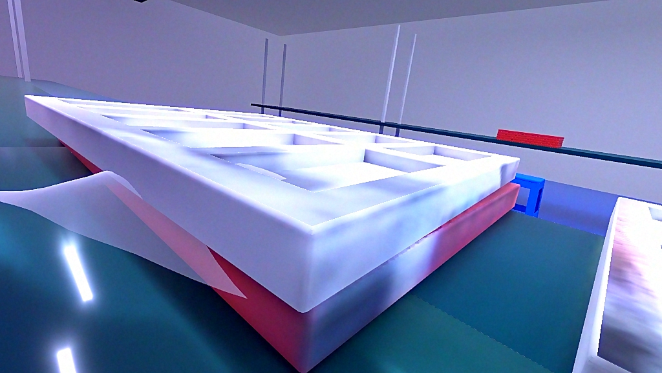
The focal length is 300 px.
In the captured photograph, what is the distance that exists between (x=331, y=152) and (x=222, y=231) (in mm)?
162

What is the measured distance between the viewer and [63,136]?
292mm

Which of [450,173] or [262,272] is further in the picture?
[450,173]

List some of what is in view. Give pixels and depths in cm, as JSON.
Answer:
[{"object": "white tray", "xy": [266, 233], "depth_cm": 10.2}]

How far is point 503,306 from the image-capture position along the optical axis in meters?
0.17

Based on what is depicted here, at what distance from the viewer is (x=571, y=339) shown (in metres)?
0.15

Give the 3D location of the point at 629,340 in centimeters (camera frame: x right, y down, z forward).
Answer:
(10.7, 5.5, 10.6)

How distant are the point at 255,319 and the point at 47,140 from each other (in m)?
0.53

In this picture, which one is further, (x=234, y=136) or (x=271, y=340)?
(x=234, y=136)

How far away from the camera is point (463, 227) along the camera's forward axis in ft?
0.74

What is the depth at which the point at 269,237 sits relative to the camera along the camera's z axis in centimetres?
10.1

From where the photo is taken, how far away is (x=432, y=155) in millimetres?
448

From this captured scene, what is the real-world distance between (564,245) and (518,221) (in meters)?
0.06

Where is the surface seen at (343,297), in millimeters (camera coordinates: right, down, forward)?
(5, 44, 118)

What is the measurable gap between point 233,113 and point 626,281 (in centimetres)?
66.4

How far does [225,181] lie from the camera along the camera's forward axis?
125 mm

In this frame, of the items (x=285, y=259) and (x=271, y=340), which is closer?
(x=285, y=259)

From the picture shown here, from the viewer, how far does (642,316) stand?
0.401 ft
